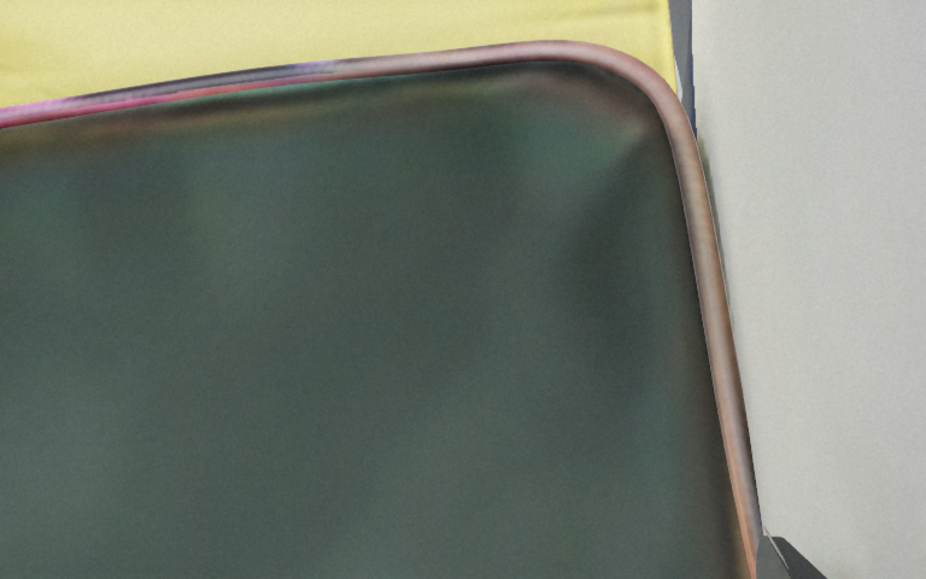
With respect to the gripper tips, the lateral displacement of the surface at (16, 553) is 5.3 cm left.
Distance from the fingertips to the surface at (445, 565): 4.4 cm.
The surface at (252, 320) is located 6.6 cm from the end effector's fingertips.
Moving straight along its axis, the tool tip reaches the level of the surface at (16, 553) after 3.7 cm.
